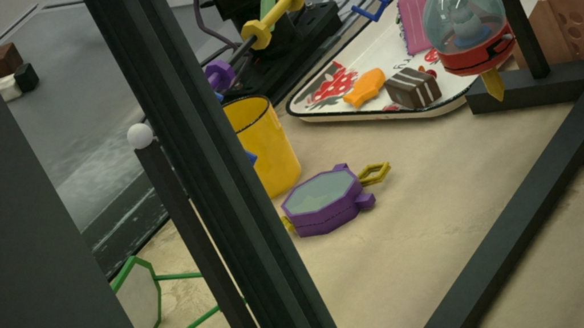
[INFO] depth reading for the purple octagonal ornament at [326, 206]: 2.04 meters
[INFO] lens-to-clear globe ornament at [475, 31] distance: 1.95 meters
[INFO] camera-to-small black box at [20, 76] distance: 2.79 meters
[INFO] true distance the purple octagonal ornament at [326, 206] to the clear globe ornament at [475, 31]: 0.24 meters
